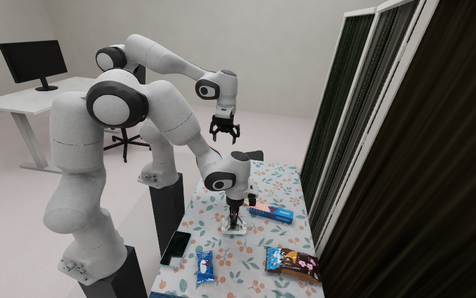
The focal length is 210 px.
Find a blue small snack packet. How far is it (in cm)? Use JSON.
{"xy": [203, 272], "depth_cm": 75.7}
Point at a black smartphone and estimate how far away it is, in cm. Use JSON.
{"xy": [170, 261], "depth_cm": 79.6}
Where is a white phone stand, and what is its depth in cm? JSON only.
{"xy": [226, 225], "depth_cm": 92.0}
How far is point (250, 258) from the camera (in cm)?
84.4
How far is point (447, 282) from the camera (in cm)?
56.4
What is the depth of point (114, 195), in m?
2.083
